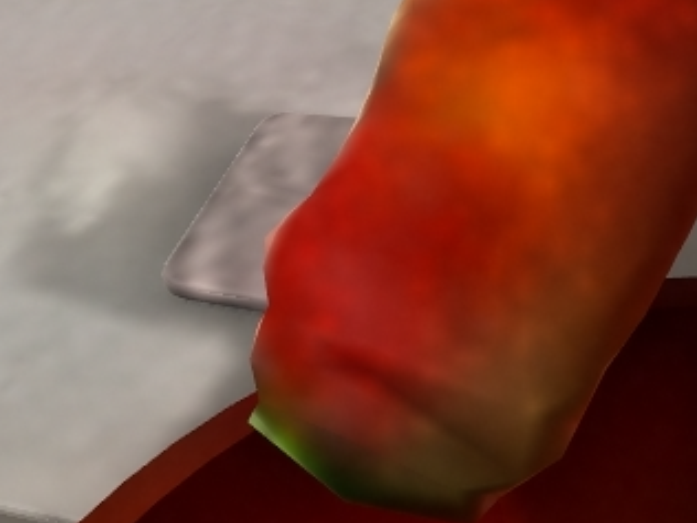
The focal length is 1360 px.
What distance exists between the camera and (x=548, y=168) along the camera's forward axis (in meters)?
0.149

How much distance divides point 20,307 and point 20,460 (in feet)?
0.129

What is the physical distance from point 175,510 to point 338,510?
0.023 metres

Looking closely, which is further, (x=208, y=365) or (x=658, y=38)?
(x=208, y=365)

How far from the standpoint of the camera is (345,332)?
0.143m

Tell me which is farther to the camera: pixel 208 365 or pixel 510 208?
pixel 208 365

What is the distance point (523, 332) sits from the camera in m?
0.140

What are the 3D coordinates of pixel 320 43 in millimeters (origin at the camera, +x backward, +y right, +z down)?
(-306, -6, -50)

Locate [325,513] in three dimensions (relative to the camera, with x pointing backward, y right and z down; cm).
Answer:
(-17.5, -0.3, 3.2)

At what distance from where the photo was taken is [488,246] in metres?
0.145

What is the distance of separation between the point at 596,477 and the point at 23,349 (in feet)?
0.341

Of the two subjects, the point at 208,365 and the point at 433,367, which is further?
the point at 208,365

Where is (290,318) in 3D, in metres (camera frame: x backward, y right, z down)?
(-0.147, -0.006, 0.006)

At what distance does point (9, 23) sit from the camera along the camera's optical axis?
336 millimetres

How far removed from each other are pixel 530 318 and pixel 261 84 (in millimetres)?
165

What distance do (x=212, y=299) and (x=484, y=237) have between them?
98mm

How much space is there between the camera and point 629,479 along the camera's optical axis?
183 mm

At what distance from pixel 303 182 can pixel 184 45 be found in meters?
0.075

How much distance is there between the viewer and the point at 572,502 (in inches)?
7.23

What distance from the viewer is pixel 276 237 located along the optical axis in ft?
0.507

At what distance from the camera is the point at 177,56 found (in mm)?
311
